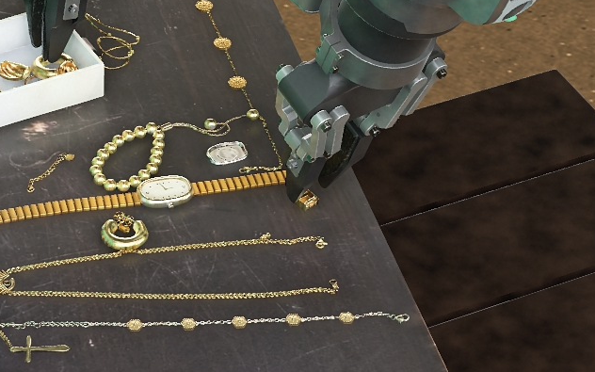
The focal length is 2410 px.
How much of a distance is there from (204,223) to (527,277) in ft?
1.349

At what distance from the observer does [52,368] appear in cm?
122.9

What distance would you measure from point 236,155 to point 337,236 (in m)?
0.086

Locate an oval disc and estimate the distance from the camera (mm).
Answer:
(224, 156), 1363 mm

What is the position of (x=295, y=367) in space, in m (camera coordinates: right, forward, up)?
(-0.001, 1.237, -0.093)

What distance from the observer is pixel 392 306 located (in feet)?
4.184

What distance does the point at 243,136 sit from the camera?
138.0 cm

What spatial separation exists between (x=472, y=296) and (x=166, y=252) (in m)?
0.403

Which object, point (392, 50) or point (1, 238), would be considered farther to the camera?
point (1, 238)

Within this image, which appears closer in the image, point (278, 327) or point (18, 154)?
point (278, 327)

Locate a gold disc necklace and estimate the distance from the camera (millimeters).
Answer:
(241, 85), 1414 millimeters

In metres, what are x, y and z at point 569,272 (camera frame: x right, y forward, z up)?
(0.189, 1.678, -0.060)

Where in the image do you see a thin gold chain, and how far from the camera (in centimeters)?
(117,39), 144.0 centimeters

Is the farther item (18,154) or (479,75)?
(479,75)

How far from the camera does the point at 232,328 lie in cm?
125.8

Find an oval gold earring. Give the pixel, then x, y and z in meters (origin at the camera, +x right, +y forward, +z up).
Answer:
[5,71], at (-0.171, 1.409, 0.067)

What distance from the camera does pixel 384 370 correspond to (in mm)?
1238

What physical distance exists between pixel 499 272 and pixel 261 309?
43.4cm

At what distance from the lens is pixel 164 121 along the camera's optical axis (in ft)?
4.554

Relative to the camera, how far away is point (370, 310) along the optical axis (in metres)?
1.272

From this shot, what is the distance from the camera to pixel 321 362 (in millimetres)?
1241
